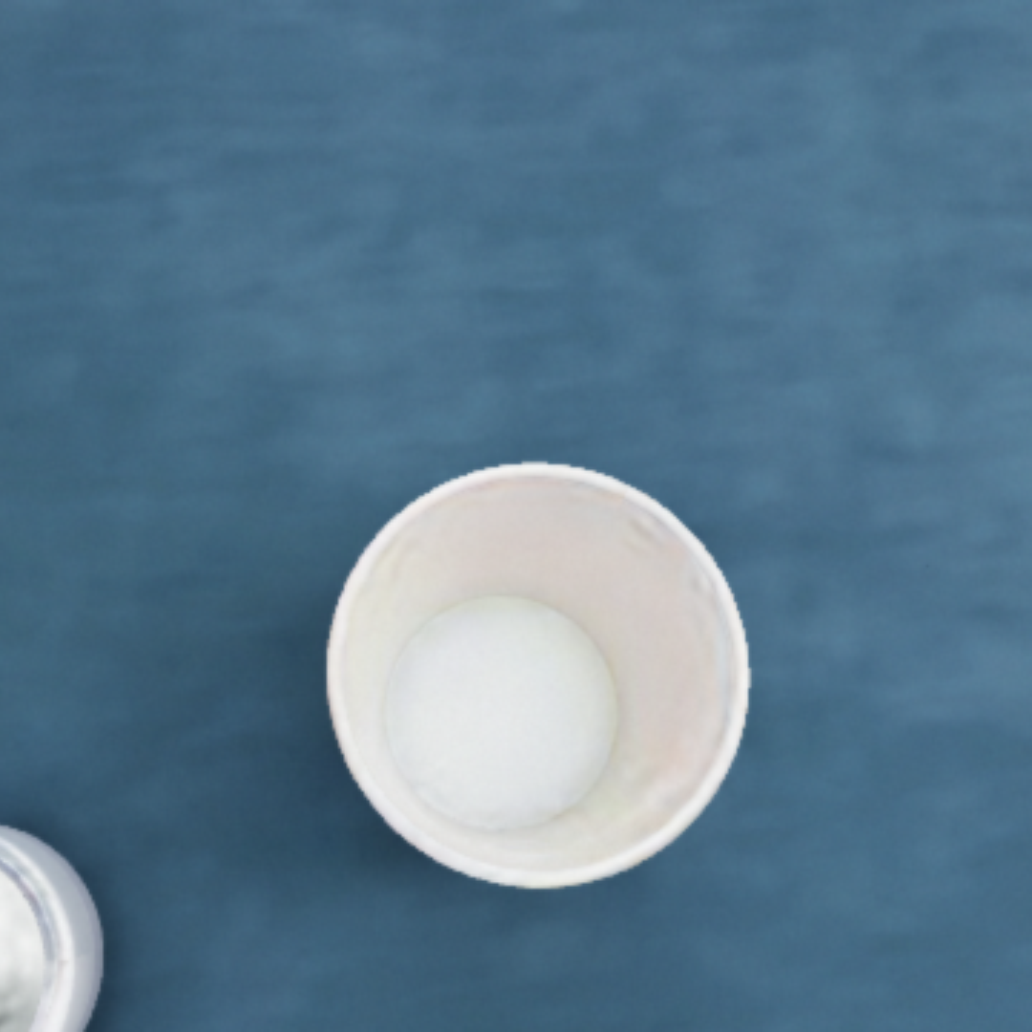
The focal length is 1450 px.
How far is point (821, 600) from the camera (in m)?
0.353
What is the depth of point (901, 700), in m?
0.349
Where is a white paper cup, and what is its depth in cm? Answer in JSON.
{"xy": [620, 683], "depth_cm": 33.3}
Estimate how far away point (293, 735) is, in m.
0.335
